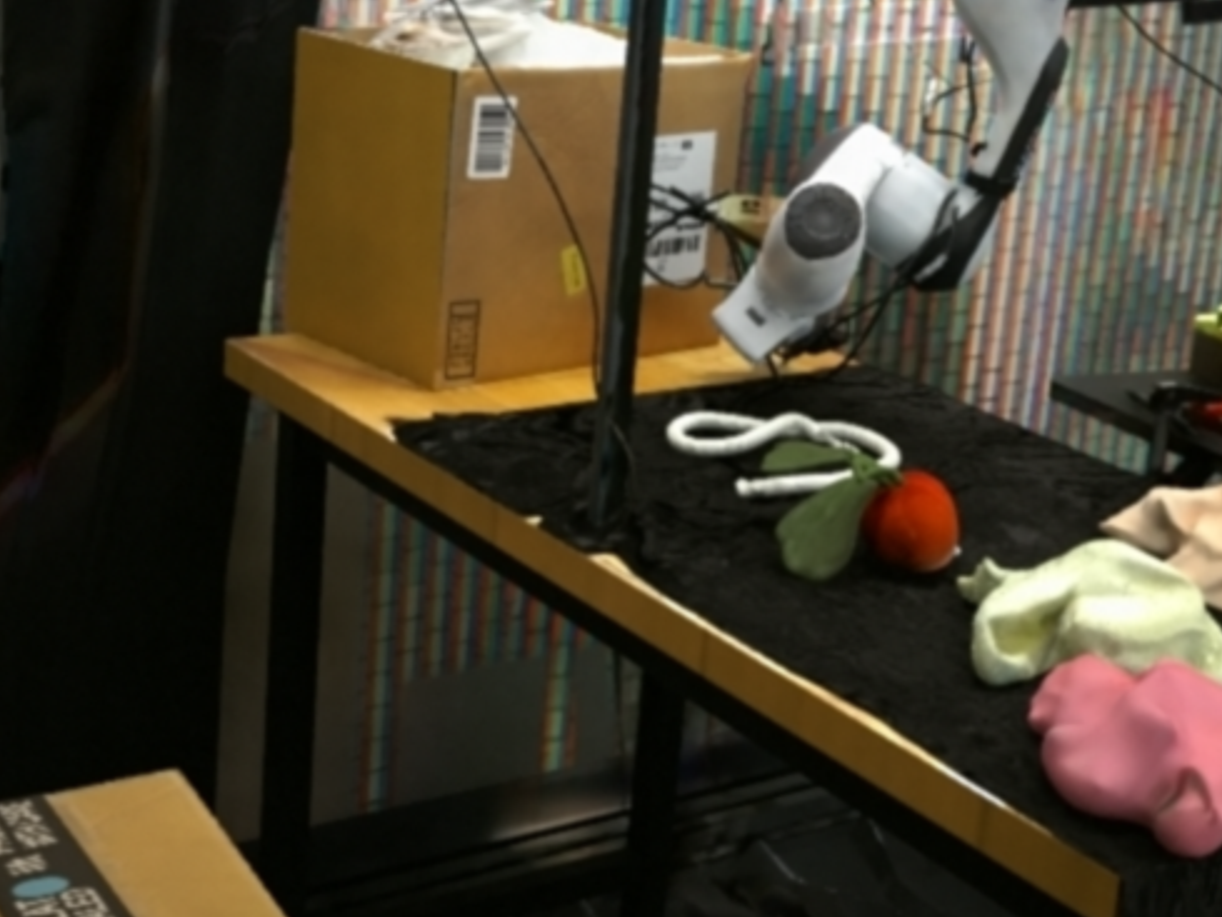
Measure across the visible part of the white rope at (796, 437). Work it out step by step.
Physical span: about 20.1 cm
Opposite edges: (667, 431), (889, 443)
Span in pixels = sqrt((889 - 667)^2 + (443 - 431)^2) = 222 px
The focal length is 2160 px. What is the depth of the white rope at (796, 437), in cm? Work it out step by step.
Depth = focal length * physical span / span in pixels = 2160 * 20.1 / 222 = 195.6 cm
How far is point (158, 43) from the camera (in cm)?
220.2
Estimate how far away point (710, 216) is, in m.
2.04
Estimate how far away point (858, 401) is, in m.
2.13
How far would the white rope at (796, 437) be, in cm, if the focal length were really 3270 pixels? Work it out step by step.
Depth = focal length * physical span / span in pixels = 3270 * 20.1 / 222 = 296.1 cm
